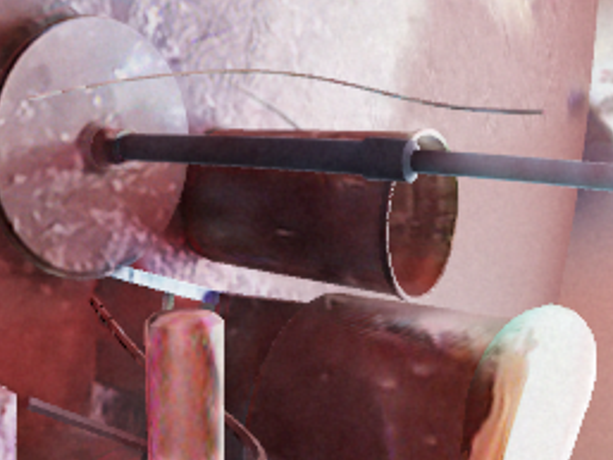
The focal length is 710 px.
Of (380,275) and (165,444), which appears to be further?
(380,275)

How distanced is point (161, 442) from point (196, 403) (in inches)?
0.55

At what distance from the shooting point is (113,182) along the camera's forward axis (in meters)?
1.102

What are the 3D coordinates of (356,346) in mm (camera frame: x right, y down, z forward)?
(65, 148, 897)

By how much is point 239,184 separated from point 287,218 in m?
0.120

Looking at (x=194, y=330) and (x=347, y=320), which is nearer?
(x=194, y=330)

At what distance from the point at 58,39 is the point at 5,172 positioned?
0.718 feet

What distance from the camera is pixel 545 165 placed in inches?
27.92

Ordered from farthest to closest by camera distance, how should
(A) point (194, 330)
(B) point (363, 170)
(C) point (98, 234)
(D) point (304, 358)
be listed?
(C) point (98, 234)
(D) point (304, 358)
(B) point (363, 170)
(A) point (194, 330)

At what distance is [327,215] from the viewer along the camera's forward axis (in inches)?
45.30

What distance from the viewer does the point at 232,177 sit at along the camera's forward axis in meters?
1.270

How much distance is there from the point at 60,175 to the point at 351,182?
0.453 m

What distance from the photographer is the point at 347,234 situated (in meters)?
1.136

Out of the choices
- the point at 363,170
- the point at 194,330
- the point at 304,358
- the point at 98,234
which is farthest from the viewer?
the point at 98,234

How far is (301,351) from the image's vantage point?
3.024 ft

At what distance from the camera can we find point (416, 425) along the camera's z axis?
2.611ft

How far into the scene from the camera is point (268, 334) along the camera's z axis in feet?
3.706

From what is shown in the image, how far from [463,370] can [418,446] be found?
0.343 feet

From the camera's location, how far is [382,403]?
2.715 ft

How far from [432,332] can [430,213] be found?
49.9cm

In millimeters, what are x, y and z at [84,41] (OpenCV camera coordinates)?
(-337, -294, 1035)

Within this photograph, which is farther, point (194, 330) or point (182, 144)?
point (182, 144)

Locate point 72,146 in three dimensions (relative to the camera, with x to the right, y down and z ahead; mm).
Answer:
(-350, -128, 1027)
